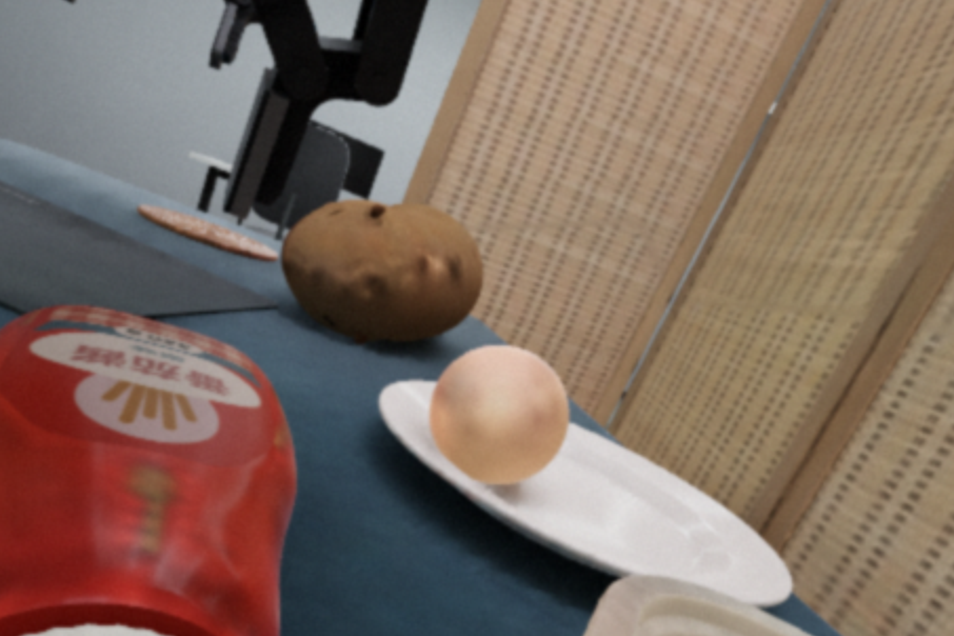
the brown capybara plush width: 99 millimeters
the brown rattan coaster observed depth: 678 millimeters
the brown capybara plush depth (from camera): 468 millimeters
